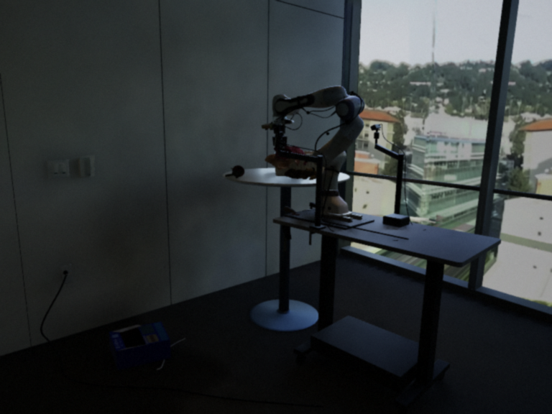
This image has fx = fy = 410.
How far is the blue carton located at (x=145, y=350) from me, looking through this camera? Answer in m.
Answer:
About 2.5m.
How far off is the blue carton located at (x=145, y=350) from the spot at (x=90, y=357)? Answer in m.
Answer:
About 0.4m.
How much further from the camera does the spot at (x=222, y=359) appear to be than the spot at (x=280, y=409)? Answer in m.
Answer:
About 0.4m.
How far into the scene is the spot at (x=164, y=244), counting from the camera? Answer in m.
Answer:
About 3.1m.
